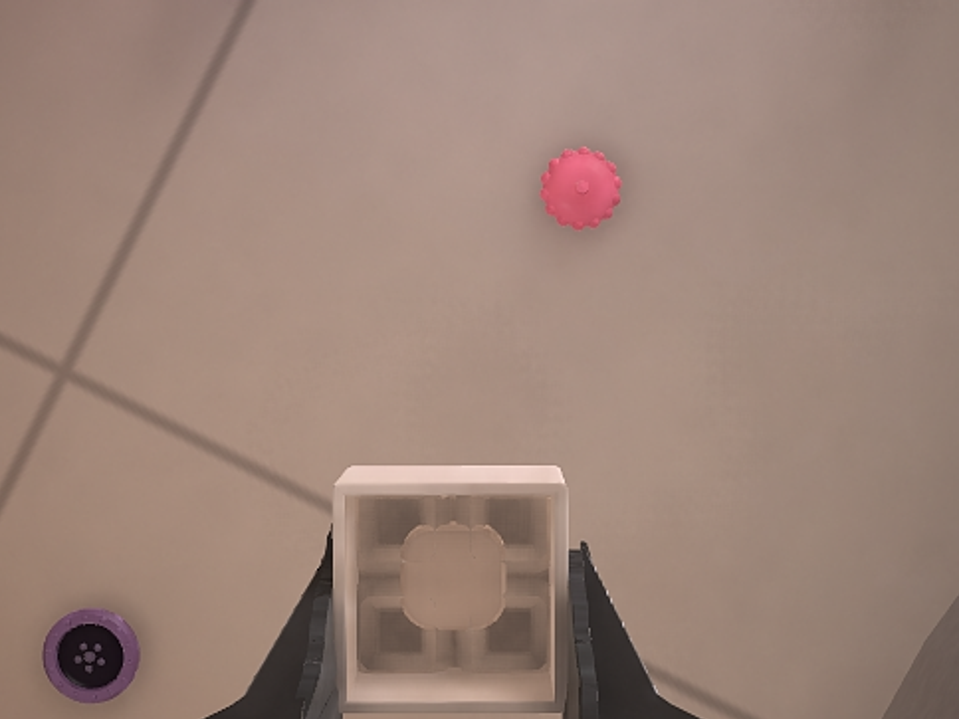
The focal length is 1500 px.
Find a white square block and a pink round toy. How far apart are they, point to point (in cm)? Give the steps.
White square block: pixel (413, 571), depth ≈ 14.4 cm
Pink round toy: pixel (589, 185), depth ≈ 48.5 cm
Gap across the image ≈ 9.4 cm
Depth gap = 48.5 − 14.4 = 34.1 cm
Distance = √(gap across the image² + depth gap²) = √(9.4² + 34.1²) = 35.4 cm
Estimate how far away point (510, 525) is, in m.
0.146
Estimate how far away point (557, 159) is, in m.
0.490
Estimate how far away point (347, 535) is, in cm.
13.6
